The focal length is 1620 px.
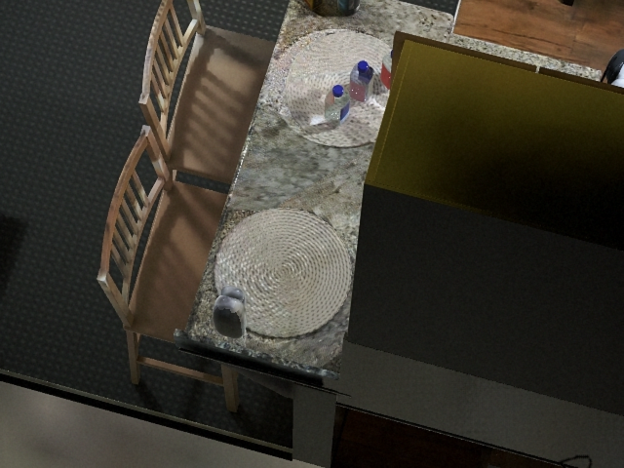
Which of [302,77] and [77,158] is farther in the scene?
[77,158]

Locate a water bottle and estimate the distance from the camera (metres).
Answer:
(363,94), 4.623 metres

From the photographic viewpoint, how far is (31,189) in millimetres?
5627

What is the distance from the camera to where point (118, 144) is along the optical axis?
18.670 ft

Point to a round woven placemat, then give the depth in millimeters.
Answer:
(299, 253), 4519 millimeters

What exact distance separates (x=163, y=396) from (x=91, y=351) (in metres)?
0.29

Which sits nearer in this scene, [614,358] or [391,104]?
[391,104]

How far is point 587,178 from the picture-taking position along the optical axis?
300.5 centimetres

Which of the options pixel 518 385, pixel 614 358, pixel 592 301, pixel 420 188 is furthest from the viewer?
pixel 518 385

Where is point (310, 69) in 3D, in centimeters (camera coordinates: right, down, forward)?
(-0.4, -47.8, 472.0)

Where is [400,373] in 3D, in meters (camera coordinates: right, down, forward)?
(0.222, 0.351, 4.075)

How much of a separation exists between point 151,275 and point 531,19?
6.217 ft

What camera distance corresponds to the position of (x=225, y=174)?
16.144ft

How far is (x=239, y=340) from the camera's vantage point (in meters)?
4.26

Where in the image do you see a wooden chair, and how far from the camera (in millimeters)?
(178, 283), 4796 millimeters

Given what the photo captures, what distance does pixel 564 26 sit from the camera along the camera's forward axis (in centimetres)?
587.4

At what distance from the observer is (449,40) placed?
4.89 metres

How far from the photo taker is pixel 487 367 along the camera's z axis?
3822mm

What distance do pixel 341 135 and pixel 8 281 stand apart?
58.17 inches

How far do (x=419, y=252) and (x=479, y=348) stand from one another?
1.786 ft
